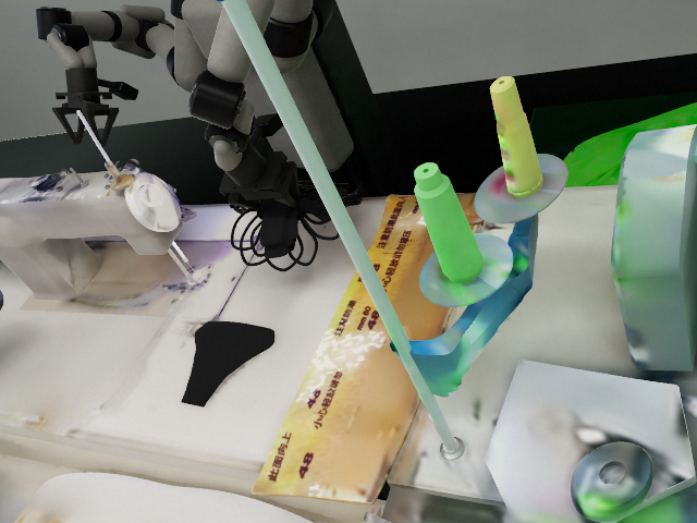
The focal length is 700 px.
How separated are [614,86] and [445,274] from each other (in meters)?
1.974

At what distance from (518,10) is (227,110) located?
1.906 meters

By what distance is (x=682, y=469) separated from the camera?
0.712 meters

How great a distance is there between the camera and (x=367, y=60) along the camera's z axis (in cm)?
287.9

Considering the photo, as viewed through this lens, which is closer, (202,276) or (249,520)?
(249,520)

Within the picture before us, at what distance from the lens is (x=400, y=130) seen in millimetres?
2732

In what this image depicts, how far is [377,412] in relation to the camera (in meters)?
0.918

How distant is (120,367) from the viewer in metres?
1.180

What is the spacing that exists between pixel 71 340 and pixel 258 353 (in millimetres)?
419

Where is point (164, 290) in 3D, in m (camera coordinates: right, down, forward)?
(-0.335, 0.053, 1.284)

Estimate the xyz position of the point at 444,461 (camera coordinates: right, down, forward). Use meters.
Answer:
(0.117, 0.242, 0.846)

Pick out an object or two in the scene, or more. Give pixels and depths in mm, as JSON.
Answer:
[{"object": "thread stand", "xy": [515, 276], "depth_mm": 777}, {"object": "green thread cone", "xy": [452, 223], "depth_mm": 697}, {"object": "white sewing machine", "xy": [29, 227], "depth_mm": 1242}]

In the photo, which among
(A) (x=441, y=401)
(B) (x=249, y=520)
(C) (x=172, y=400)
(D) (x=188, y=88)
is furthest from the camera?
(D) (x=188, y=88)

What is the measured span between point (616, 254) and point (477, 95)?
210.5cm

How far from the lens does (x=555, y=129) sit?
5.463 ft

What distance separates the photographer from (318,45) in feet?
4.582

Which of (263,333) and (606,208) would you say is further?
(263,333)

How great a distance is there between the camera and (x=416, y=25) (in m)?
2.682
